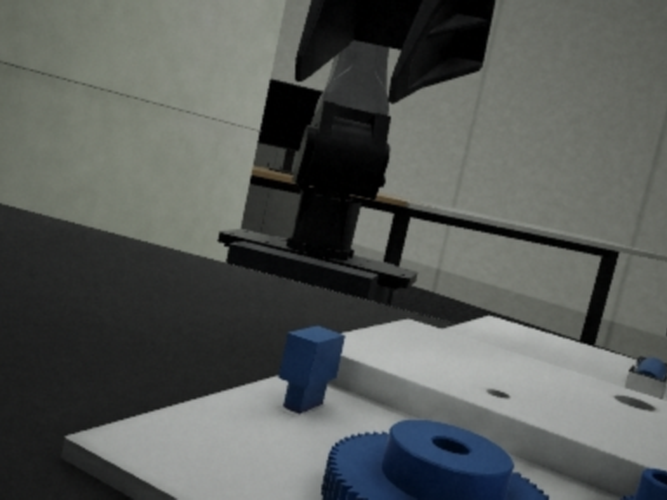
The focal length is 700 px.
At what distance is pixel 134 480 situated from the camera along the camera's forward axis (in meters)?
0.174

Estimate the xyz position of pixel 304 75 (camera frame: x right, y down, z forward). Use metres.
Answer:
(-0.013, -0.081, 0.324)

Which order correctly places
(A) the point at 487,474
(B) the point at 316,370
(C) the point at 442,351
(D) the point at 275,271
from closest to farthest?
1. (A) the point at 487,474
2. (B) the point at 316,370
3. (C) the point at 442,351
4. (D) the point at 275,271

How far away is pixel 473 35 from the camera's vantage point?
1.157 ft

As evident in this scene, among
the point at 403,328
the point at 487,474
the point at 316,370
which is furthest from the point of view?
the point at 403,328

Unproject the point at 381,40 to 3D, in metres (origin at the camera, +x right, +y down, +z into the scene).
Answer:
(0.026, -0.114, 0.379)

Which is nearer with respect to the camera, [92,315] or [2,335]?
[2,335]

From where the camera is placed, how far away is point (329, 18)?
0.334m

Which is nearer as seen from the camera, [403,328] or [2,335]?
[2,335]

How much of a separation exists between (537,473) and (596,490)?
0.062ft

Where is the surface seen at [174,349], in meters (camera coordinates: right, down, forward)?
(-0.068, 0.043, 0.300)

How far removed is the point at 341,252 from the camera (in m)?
0.686

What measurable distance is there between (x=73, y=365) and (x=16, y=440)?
2.59 inches

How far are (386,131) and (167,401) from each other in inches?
18.21

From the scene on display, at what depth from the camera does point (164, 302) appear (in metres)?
0.376

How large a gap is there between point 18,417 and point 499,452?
138mm

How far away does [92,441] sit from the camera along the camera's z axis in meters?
0.187

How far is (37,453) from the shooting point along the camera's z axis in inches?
7.36

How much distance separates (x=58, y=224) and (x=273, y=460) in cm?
41.0

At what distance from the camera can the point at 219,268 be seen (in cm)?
51.1

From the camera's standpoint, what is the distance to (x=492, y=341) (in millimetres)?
430

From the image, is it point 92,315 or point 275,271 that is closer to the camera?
point 92,315

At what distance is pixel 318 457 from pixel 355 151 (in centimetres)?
47.1
